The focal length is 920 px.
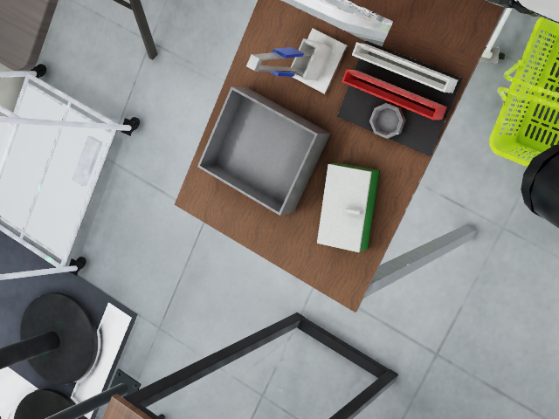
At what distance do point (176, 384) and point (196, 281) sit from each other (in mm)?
790

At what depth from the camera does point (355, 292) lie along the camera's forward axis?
62.63 inches

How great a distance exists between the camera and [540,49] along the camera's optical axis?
2.189m

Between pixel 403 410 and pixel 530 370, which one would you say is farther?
pixel 403 410

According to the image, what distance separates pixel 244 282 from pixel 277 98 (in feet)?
3.825

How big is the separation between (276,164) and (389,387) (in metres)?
1.127

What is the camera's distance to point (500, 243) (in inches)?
93.71

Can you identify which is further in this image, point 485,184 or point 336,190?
point 485,184

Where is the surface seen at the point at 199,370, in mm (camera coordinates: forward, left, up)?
(2090, 181, -365)

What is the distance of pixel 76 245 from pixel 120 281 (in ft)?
0.638

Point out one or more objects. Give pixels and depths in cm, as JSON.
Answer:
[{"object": "grey open box", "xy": [272, 168], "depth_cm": 162.8}, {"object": "holder", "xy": [401, 115], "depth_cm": 150.8}, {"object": "white metal rack", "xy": [38, 215], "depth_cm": 287.7}, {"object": "green basket", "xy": [501, 144], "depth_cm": 222.9}, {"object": "post", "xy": [60, 315], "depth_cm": 296.1}, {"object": "green white box", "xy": [351, 226], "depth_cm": 153.2}]

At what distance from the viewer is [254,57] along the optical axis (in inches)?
53.51

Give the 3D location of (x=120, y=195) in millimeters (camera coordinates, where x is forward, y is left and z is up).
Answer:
(2859, 491, 42)

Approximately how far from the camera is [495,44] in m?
2.336

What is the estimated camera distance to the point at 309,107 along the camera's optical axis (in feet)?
5.228

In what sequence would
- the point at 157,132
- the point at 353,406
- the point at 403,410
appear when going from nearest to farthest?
the point at 353,406, the point at 403,410, the point at 157,132

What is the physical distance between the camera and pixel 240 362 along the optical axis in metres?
2.737

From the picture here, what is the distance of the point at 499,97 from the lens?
2345 millimetres
